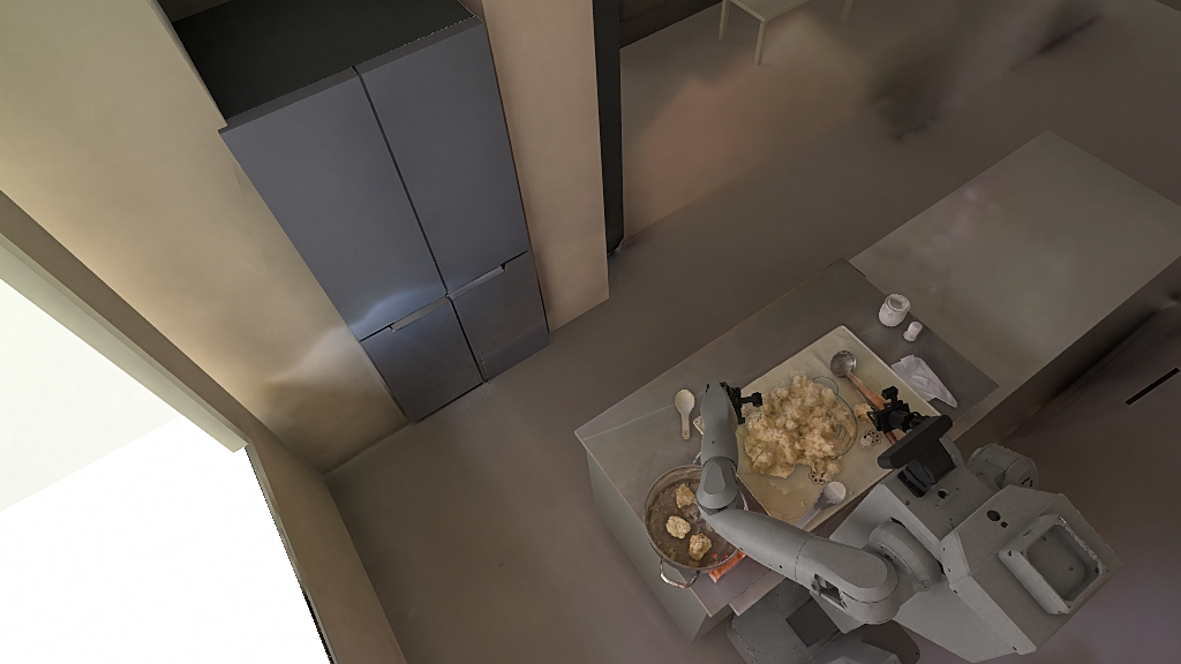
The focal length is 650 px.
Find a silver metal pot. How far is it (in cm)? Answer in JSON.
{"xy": [654, 511], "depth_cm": 207.2}
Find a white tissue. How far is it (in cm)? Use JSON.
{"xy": [911, 371], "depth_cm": 227.2}
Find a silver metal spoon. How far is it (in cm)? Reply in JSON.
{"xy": [829, 495], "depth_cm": 206.5}
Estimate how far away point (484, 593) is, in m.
2.878
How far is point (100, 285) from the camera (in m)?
1.858
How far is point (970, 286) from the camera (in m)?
2.657
